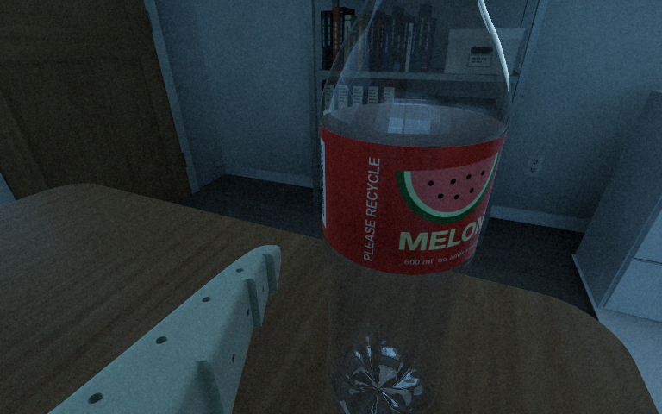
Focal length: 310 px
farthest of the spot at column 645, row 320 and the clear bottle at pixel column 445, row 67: spot at column 645, row 320
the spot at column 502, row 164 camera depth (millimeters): 1350
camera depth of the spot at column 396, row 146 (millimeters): 85
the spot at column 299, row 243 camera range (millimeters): 336
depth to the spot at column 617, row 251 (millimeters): 1082
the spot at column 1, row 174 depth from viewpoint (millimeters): 1195
